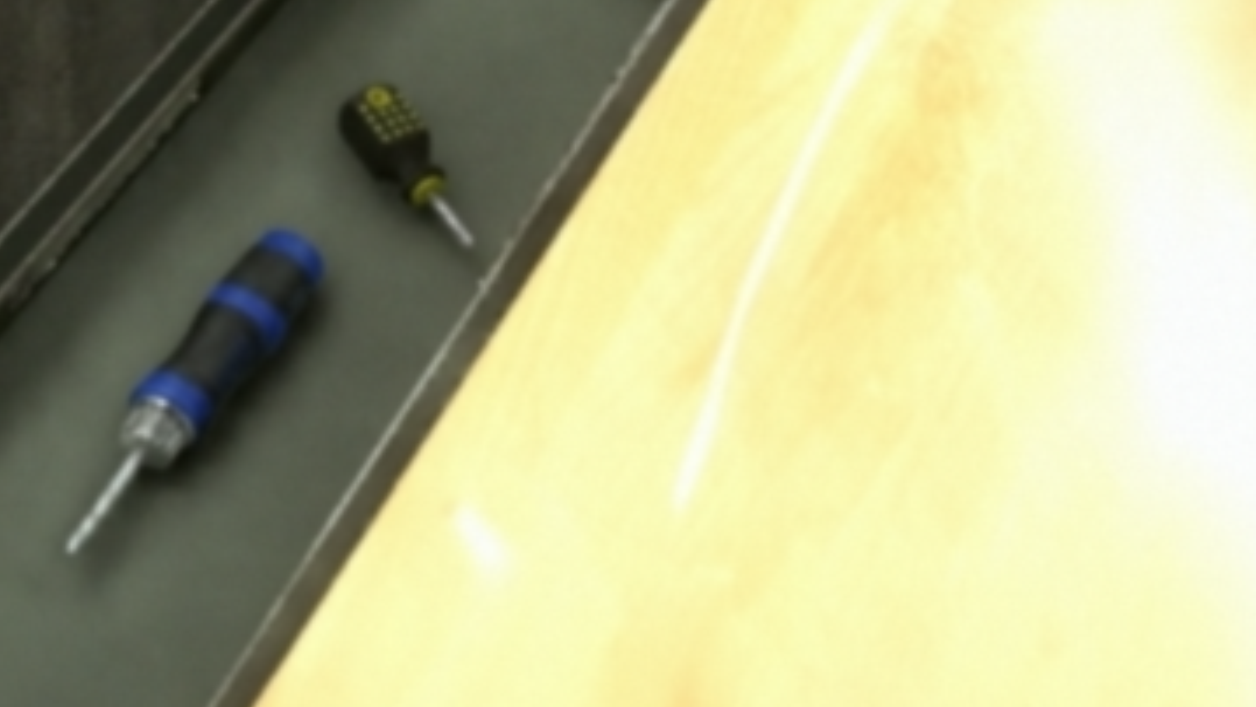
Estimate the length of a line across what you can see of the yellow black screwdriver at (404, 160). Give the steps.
Actual size ≈ 9.4 cm
Endpoints: (355, 94), (470, 248)
Size in pixels = √((470 − 355)² + (248 − 94)²) = 192 px
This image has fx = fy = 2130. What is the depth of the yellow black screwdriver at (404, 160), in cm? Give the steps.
Distance = focal length × actual size / size in pixels = 2130 × 9.4 / 192 = 104.3 cm
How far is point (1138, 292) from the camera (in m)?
0.704
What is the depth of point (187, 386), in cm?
88.7
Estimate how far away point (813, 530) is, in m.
0.619
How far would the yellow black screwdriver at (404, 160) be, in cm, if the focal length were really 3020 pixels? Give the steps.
Distance = focal length × actual size / size in pixels = 3020 × 9.4 / 192 = 147.9 cm
